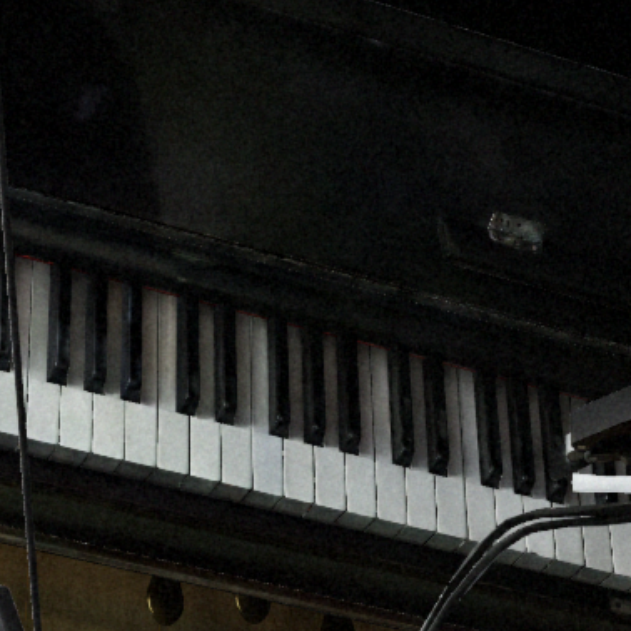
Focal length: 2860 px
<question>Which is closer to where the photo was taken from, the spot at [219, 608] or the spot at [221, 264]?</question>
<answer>the spot at [221, 264]</answer>
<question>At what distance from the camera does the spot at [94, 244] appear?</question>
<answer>1.97 m</answer>
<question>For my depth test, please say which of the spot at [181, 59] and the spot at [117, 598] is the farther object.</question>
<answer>the spot at [117, 598]</answer>
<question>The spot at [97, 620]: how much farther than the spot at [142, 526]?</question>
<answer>0.80 m</answer>
